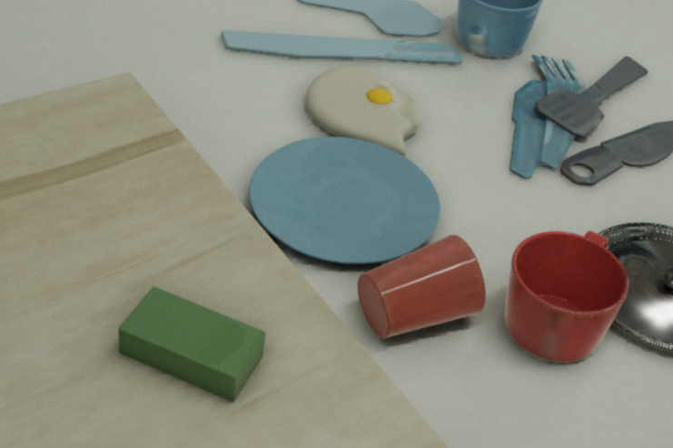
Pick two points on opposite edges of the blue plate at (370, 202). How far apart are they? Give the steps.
Physical span ~ 10.5 cm
Edges: (250, 181), (438, 219)
Span in the image = sqrt((438 - 250)**2 + (219 - 181)**2) = 192 px
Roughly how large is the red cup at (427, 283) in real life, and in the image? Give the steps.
Physical span ~ 6.2 cm
Edges: (359, 301), (480, 270)
Span in the image = sqrt((480 - 359)**2 + (301 - 270)**2) = 125 px
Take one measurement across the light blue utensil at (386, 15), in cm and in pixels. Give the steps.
Physical span ~ 9.9 cm
Edges: (302, 3), (442, 24)
Span in the image = sqrt((442 - 302)**2 + (24 - 3)**2) = 142 px
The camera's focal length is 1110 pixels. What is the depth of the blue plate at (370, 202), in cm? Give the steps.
Distance from the camera = focal length * physical span / span in the image = 1110 * 10.5 / 192 = 60.7 cm
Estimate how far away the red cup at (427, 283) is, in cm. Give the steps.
Distance from the camera = focal length * physical span / span in the image = 1110 * 6.2 / 125 = 55.1 cm
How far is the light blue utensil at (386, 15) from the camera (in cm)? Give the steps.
Distance from the camera = focal length * physical span / span in the image = 1110 * 9.9 / 142 = 77.4 cm
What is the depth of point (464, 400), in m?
0.52
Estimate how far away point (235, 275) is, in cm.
54.4
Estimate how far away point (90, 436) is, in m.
0.46
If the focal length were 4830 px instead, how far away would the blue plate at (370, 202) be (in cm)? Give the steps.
Distance from the camera = focal length * physical span / span in the image = 4830 * 10.5 / 192 = 264.1 cm
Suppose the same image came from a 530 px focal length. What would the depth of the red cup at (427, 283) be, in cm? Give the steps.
Distance from the camera = focal length * physical span / span in the image = 530 * 6.2 / 125 = 26.3 cm
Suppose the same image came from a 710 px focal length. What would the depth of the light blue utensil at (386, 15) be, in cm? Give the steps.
Distance from the camera = focal length * physical span / span in the image = 710 * 9.9 / 142 = 49.5 cm
